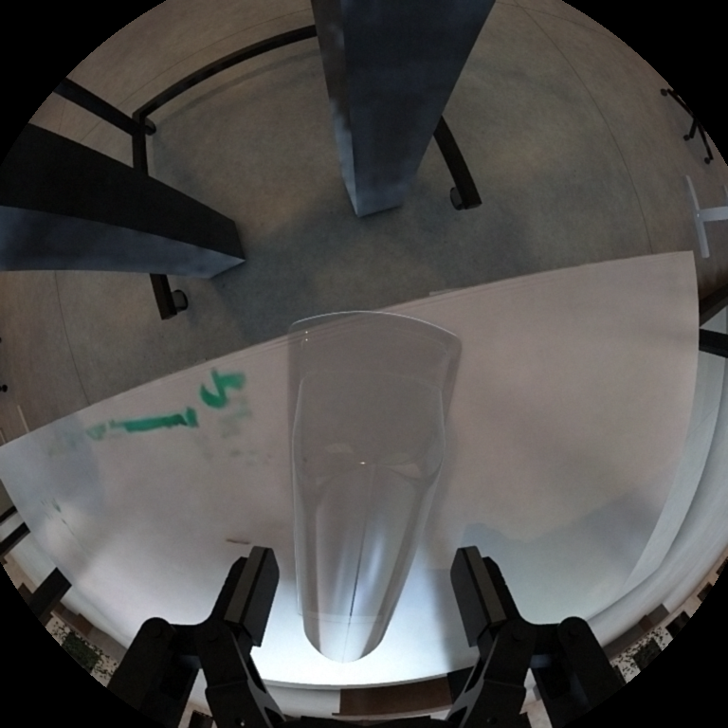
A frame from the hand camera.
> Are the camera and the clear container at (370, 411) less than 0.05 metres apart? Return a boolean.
False
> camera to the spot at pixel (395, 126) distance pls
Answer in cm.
31.6
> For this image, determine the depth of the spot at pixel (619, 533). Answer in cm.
13.0
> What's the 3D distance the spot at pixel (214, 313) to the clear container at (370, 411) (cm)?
90.1
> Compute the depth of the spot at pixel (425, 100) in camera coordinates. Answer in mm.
257
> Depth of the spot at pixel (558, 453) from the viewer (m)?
0.110
